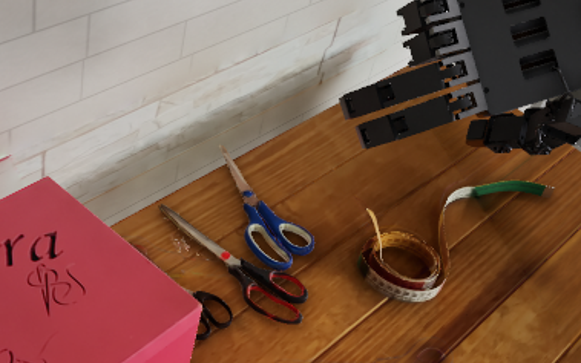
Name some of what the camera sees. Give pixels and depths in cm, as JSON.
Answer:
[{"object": "black-handled scissors", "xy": [196, 294], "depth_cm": 94.3}, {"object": "coiled measuring tape", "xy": [405, 241], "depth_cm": 105.8}, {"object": "blue handled scissors", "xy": [249, 195], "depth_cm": 106.6}]

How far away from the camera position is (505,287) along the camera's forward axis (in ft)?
3.467

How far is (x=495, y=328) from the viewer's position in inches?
39.61

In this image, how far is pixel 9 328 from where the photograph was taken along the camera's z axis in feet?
2.471

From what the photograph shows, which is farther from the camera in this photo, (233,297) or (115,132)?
(115,132)

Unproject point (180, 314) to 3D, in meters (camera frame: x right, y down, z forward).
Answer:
(-0.098, 0.119, 0.798)

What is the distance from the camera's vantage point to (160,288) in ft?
2.673

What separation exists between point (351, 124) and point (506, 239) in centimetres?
26.5

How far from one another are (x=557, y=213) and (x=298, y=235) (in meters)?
0.373

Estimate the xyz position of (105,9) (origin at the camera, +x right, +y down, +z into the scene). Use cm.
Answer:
(-19.1, -17.7, 92.9)

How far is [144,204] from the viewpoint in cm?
122.3

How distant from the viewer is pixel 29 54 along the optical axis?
88.8 cm

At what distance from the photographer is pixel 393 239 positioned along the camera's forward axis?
3.468 feet

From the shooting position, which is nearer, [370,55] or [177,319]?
[177,319]

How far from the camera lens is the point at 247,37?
1.162 m

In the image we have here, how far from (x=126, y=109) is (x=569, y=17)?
0.525m

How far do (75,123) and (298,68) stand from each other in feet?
1.346

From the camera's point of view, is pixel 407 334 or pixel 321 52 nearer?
pixel 407 334
